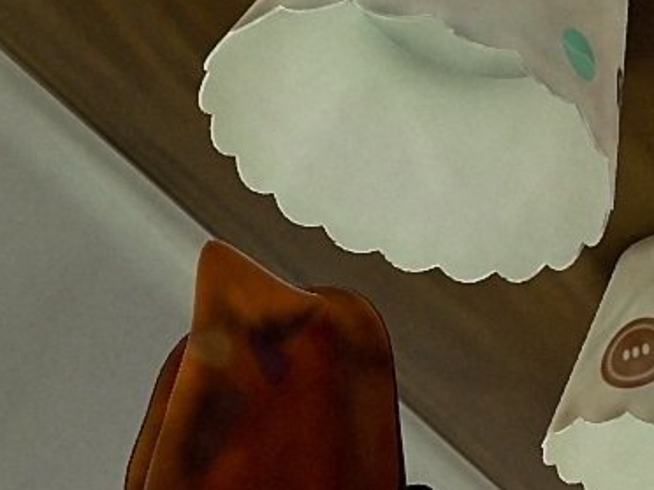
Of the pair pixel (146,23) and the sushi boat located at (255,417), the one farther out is pixel (146,23).
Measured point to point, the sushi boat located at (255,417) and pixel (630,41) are 98 millimetres apart.
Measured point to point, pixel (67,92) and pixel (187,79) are 44 millimetres apart.
